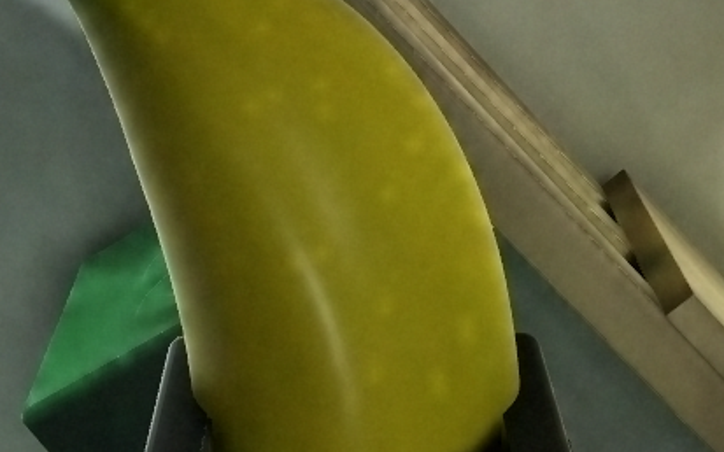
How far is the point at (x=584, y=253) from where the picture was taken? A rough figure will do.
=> That's 7 in.
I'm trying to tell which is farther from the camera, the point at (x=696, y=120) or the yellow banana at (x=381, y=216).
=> The farther one is the point at (x=696, y=120).
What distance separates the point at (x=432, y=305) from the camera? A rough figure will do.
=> 5 in.
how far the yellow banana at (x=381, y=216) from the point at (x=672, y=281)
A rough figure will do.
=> approx 3 in
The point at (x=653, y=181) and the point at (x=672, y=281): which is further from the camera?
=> The point at (x=653, y=181) is the more distant one.
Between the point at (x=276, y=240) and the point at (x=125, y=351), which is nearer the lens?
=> the point at (x=276, y=240)
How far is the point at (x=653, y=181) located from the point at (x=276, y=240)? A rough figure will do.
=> It comes to 5 in.
